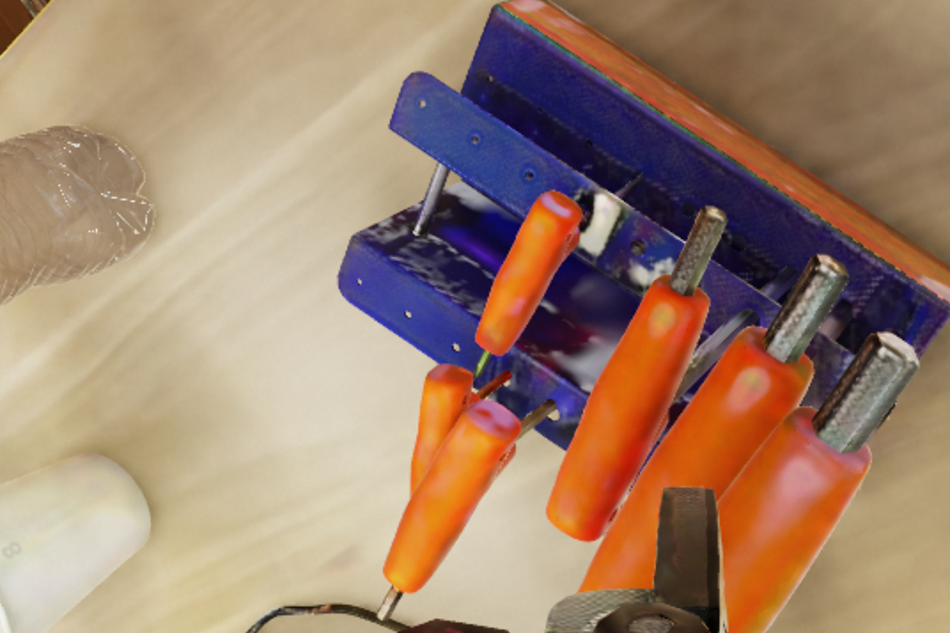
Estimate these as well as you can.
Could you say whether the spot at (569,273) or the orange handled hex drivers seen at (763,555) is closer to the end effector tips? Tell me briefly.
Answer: Closer one's the orange handled hex drivers seen at (763,555).
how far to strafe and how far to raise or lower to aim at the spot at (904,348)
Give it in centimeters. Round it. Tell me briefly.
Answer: Roughly 2 cm to the right and 1 cm up.
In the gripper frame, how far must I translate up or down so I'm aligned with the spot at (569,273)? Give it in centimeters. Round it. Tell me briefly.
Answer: It's 4 cm down.
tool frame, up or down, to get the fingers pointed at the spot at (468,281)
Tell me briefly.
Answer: You'd move down.
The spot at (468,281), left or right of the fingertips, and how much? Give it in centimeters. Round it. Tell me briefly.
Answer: 9 cm to the left, more or less.
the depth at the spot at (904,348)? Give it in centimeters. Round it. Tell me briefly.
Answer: I'd say 22 cm.
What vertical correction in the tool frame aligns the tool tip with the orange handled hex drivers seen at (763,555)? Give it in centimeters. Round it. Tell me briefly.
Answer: Shift 3 cm down.
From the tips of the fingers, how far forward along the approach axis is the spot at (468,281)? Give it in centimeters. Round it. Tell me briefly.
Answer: About 29 cm along the axis.
